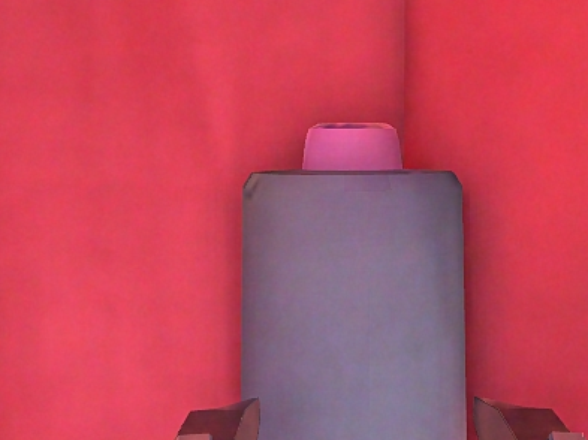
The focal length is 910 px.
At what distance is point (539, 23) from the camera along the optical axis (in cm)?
23.2

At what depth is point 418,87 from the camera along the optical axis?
0.284 meters

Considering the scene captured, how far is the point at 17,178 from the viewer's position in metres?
0.251

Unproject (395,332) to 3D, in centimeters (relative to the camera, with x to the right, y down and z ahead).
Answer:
(2.6, 2.9, 23.4)

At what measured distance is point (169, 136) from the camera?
0.870 feet

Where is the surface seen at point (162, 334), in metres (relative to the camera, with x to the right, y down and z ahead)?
(-0.038, 0.034, 0.268)

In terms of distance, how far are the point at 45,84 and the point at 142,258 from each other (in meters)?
0.055

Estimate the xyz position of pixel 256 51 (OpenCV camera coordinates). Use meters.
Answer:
(-0.011, -0.050, 0.273)

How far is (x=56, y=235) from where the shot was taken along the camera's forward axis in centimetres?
25.6

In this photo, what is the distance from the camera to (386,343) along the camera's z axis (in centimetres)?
23.3

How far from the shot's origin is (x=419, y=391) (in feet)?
0.779

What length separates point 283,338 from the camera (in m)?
0.240

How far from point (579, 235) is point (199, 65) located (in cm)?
11.8

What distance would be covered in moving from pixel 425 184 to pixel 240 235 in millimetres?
65

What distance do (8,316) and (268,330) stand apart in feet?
0.235

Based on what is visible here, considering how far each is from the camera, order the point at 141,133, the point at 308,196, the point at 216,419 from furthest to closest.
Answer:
the point at 141,133 → the point at 308,196 → the point at 216,419

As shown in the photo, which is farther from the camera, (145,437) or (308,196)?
(145,437)

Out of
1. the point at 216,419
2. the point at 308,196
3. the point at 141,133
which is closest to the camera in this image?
the point at 216,419

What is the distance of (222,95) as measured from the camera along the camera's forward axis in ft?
0.885

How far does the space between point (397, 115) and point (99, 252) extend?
102 millimetres

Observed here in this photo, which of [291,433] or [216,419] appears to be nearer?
[216,419]

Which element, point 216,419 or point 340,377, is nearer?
point 216,419

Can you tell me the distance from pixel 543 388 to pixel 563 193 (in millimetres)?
52
